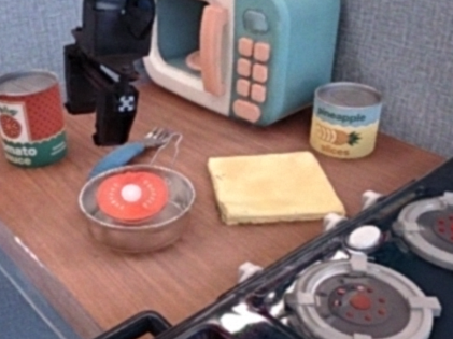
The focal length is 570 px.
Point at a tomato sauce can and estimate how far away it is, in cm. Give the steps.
Location: (31, 129)
Edge pixels: (22, 70), (36, 167)
Span in the image = sqrt((36 - 22)**2 + (167 - 70)**2) = 98 px
True span ~ 10.3 cm
Depth = focal length * true span / span in the image = 570 * 10.3 / 98 = 59.9 cm
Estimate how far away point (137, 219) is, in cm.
47.0
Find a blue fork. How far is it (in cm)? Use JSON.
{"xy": [136, 149], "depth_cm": 58.0}
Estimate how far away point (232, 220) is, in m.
0.489
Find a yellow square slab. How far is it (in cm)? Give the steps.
Location: (269, 199)
Edge pixels: (215, 192), (330, 184)
Span in the image = sqrt((330 - 215)**2 + (192 - 184)**2) = 115 px
True span ~ 10.7 cm
Depth = focal length * true span / span in the image = 570 * 10.7 / 115 = 53.0 cm
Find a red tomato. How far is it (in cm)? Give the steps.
Location: (118, 189)
Edge pixels: (96, 201), (167, 194)
Span in the image = sqrt((167 - 96)**2 + (201 - 194)**2) = 71 px
True span ~ 5.9 cm
Depth = focal length * true span / span in the image = 570 * 5.9 / 71 = 47.4 cm
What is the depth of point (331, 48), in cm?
63.1
